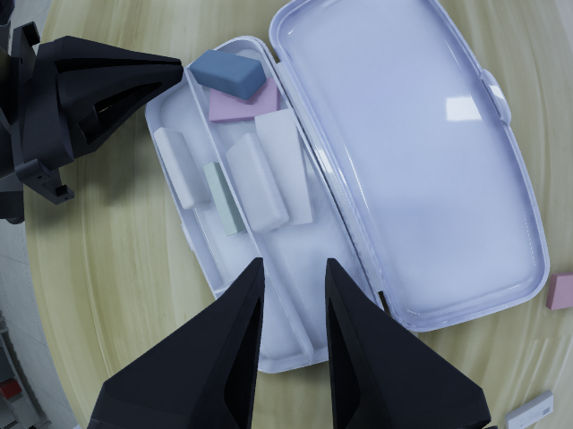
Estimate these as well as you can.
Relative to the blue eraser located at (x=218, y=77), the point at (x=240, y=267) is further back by 1.4 inches.
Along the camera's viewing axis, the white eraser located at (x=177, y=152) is 6.3 inches out.
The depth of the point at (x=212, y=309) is 2.7 inches.
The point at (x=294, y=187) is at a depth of 6.0 inches.
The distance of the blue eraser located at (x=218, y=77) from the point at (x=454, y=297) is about 6.9 inches.
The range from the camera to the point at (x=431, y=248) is 5.5 inches.
